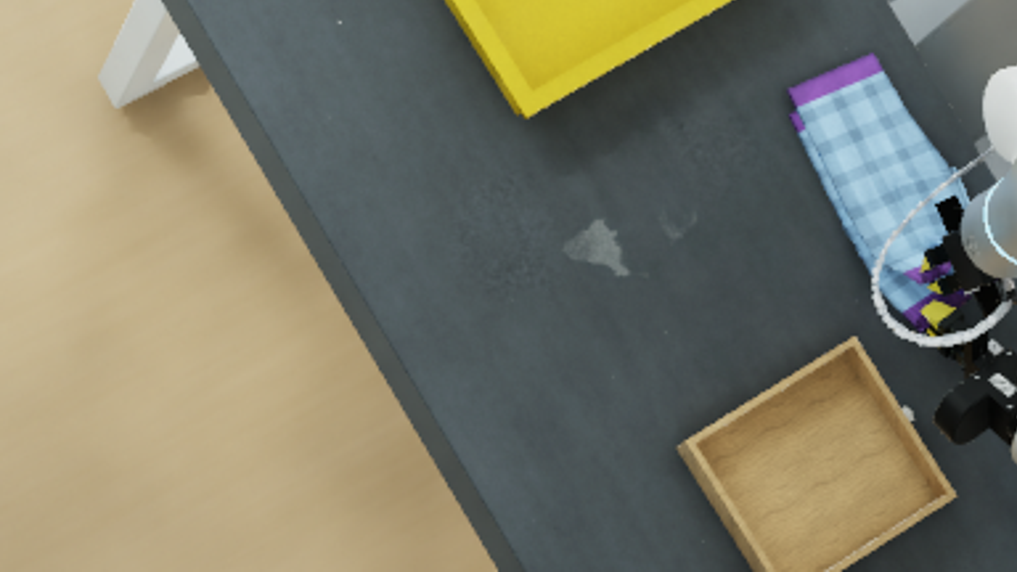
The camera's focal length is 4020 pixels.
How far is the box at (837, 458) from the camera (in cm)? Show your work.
True size ~ 25.4 cm
Edges: (725, 529), (911, 413)
Size in pixels = sqrt((911 - 725)**2 + (529 - 413)**2) = 219 px
Depth = focal length * true size / size in pixels = 4020 * 25.4 / 219 = 466.2 cm
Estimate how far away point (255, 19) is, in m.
4.47
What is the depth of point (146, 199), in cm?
517.5
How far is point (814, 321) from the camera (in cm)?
450.5
